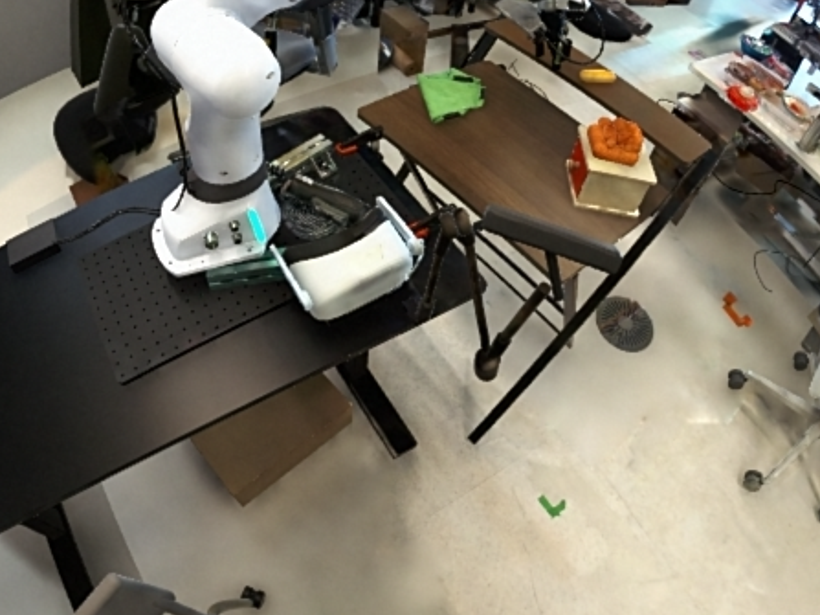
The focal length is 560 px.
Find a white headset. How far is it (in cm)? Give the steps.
Pixel: (371, 267)
Edges: (291, 287), (410, 232)
Size in the image = sqrt((410 - 291)^2 + (287 - 232)^2) = 131 px
True size ≈ 19.6 cm
Depth = focal length * true size / size in the image = 560 * 19.6 / 131 = 83.8 cm
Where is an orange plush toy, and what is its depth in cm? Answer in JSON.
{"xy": [622, 140], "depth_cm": 99.4}
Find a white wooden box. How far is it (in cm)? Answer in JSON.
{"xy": [613, 186], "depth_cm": 105.1}
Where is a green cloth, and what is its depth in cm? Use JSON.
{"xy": [450, 101], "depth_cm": 124.1}
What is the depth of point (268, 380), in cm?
85.2
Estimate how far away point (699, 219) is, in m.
2.144
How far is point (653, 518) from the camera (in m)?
1.523
